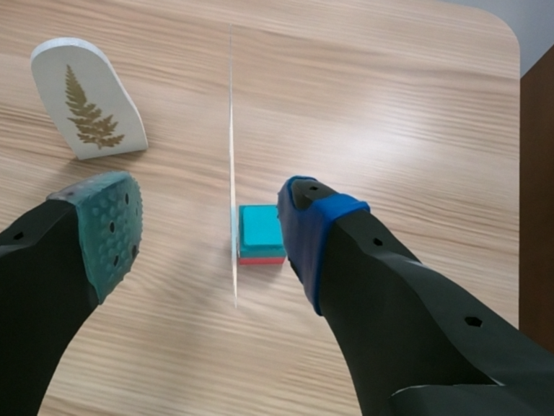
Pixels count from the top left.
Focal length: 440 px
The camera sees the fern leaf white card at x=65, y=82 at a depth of 0.260 m.
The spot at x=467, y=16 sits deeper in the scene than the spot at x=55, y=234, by 0.335 m.
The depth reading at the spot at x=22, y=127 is 0.340 m.
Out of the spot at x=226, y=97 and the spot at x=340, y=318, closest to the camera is the spot at x=340, y=318.
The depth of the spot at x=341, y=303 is 0.094 m.
